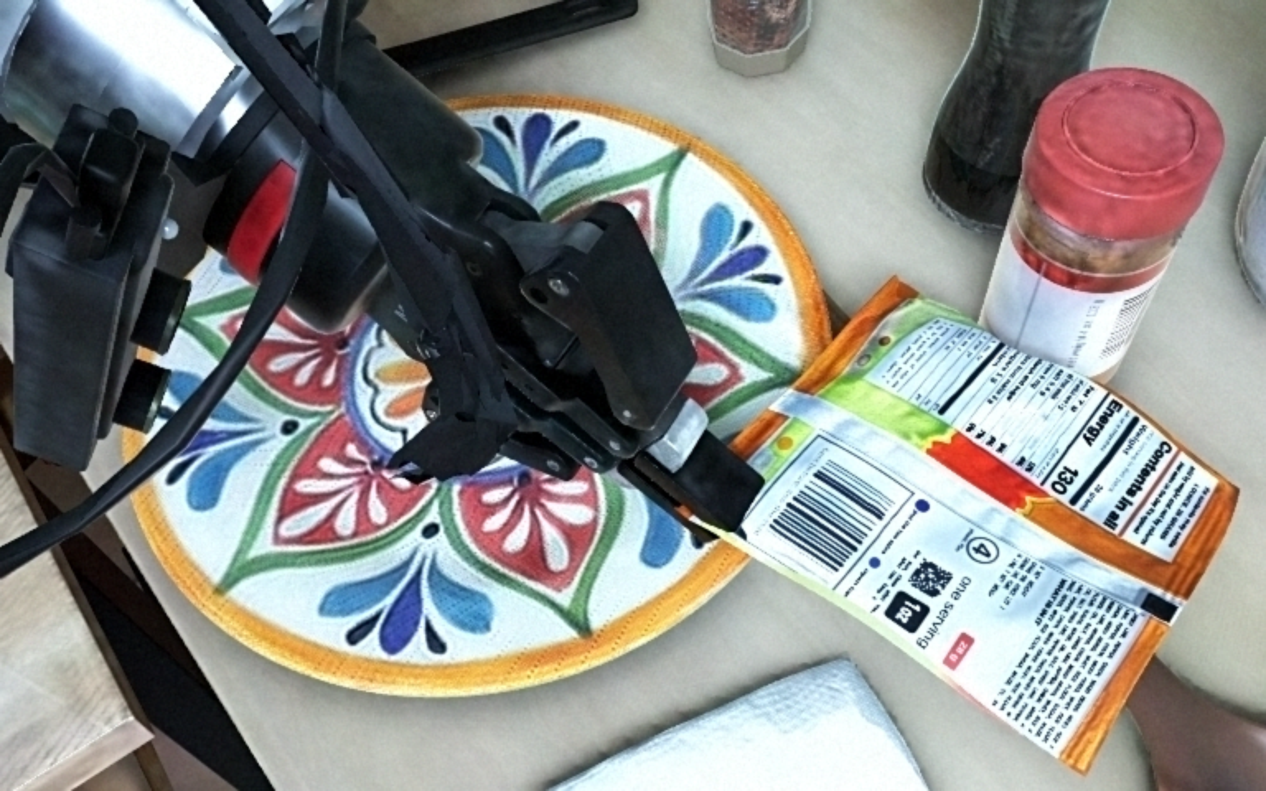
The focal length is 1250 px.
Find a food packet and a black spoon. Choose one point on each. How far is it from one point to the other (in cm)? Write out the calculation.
Food packet: at (1040, 536), depth ≈ 36.6 cm
Black spoon: at (551, 27), depth ≈ 57.7 cm
Difference in the image plane ≈ 26.3 cm
Depth difference = 57.7 − 36.6 = 21.1 cm
Total distance = √(difference in the image plane² + depth difference²) = √(26.3² + 21.1²) = 33.7 cm
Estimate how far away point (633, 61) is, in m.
0.571
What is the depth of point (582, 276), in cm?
30.7
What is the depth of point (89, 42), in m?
0.308
